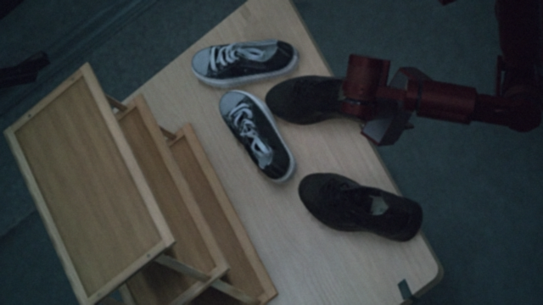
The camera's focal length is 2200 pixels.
Q1. the depth at the black sneaker at (x=404, y=219)?
a) 20.9 feet b) 13.8 feet
A1. b

Q2. the depth at the surface at (x=261, y=270)?
a) 29.3 feet b) 14.4 feet
A2. b

Q3. the depth at the surface at (x=107, y=154)?
a) 56.4 feet b) 6.9 feet c) 13.9 feet d) 28.0 feet
A3. c

